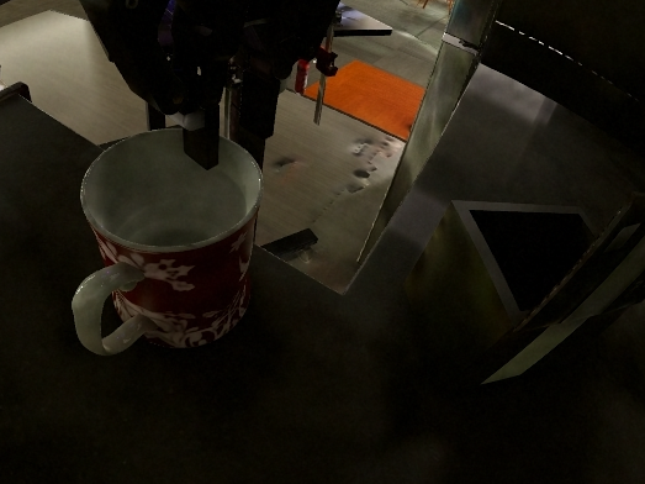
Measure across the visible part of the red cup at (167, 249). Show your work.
Actual span ≈ 12.7 cm
Edge pixels: (160, 345), (176, 128)
Span in pixels = √((176 − 160)² + (345 − 128)²) = 218 px
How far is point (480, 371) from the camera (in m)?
0.19
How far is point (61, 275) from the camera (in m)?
0.24
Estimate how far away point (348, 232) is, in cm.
152.2
